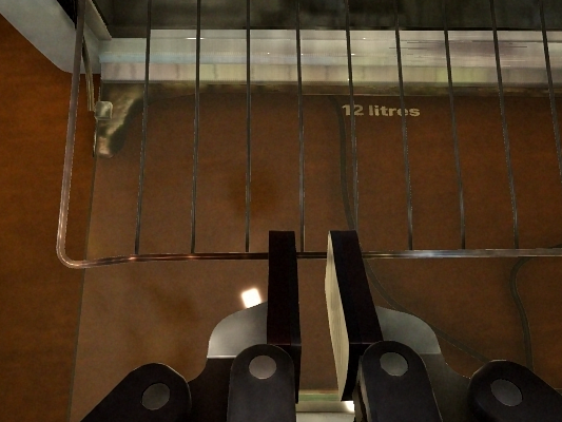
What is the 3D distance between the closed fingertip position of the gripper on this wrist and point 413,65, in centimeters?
14.6

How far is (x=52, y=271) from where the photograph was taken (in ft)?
0.82

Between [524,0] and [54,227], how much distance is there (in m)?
0.27

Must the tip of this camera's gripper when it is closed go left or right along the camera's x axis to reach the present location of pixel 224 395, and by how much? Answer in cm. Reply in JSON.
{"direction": "left", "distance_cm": 1.9}

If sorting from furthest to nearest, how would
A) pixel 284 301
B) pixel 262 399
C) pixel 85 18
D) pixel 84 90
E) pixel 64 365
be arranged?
1. pixel 84 90
2. pixel 64 365
3. pixel 85 18
4. pixel 284 301
5. pixel 262 399

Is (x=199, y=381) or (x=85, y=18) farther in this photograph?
(x=85, y=18)

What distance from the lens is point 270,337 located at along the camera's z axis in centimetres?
10.0

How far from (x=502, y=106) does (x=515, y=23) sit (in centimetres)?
8.2

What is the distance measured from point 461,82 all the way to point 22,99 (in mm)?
230

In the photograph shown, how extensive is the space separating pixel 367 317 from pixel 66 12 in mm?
178

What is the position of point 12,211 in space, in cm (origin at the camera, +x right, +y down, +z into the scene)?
(-13.9, 0.0, 25.5)

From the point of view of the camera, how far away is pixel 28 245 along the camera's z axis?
25.2cm

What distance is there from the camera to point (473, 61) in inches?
9.46

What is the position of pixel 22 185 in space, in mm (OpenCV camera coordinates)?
(-135, -14, 258)

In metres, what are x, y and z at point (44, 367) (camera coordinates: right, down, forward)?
(-0.115, 0.076, 0.240)

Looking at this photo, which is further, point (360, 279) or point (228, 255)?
point (228, 255)

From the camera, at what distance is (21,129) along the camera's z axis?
10.41 inches

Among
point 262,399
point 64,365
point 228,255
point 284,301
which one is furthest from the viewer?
point 64,365

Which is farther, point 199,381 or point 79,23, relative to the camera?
point 79,23

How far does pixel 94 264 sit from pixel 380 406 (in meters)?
0.13

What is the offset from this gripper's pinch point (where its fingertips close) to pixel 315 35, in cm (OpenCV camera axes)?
(0.8, -9.7, 10.5)

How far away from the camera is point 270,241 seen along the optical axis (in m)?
0.12

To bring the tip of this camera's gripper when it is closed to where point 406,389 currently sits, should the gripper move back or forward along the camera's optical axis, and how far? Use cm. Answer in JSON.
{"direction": "back", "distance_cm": 4.7}

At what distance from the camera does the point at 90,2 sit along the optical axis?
0.21 m

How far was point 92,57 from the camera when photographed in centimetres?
23.3

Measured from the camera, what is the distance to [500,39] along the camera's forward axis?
242mm

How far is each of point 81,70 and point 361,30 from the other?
139mm
